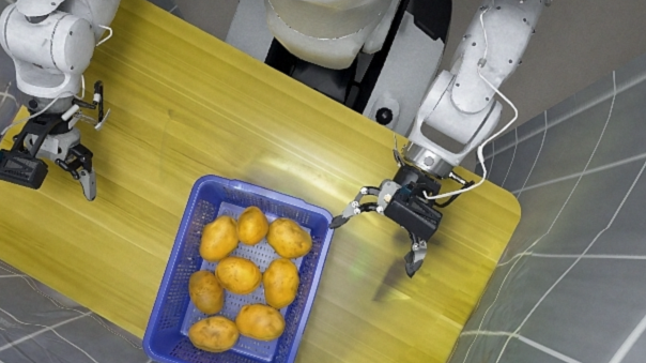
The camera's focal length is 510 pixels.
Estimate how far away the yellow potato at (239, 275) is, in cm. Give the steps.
Physical size ~ 8.3 cm
Edge pixels: (223, 259), (254, 290)
Apparent size = sqrt((254 - 223)**2 + (290 - 259)**2) = 44 px
Distance = focal length * physical size / apparent size = 510 * 8.3 / 44 = 96.2 cm
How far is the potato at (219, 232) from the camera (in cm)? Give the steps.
Physical size ~ 8.4 cm
Edge pixels: (219, 216), (219, 261)
Apparent size = 261 - 216 = 45 px
Distance = focal length * physical size / apparent size = 510 * 8.4 / 45 = 95.2 cm
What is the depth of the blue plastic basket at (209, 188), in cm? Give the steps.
Physical size ~ 26.3 cm
Edge pixels: (167, 262), (310, 308)
Apparent size = sqrt((310 - 167)**2 + (308 - 262)**2) = 150 px
Distance = focal length * physical size / apparent size = 510 * 26.3 / 150 = 89.4 cm
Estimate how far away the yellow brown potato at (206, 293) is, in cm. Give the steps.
Physical size ~ 7.9 cm
Edge pixels: (206, 270), (206, 313)
Apparent size = 313 - 270 = 43 px
Distance = focal length * physical size / apparent size = 510 * 7.9 / 43 = 93.7 cm
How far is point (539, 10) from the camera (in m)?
0.713
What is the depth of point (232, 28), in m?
1.469
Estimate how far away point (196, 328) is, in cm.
95.1
